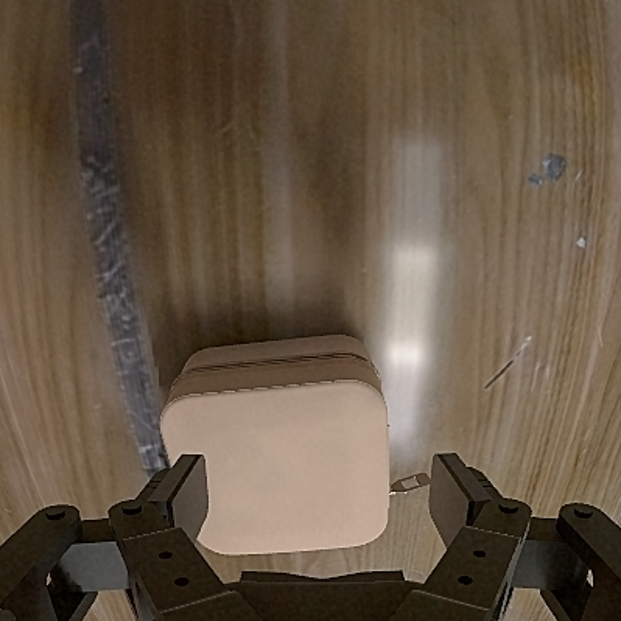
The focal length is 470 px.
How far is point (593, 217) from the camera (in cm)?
20.0
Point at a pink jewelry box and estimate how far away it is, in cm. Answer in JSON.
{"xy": [248, 408], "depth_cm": 18.7}
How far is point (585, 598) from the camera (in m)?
0.088
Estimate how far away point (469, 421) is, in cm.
25.1
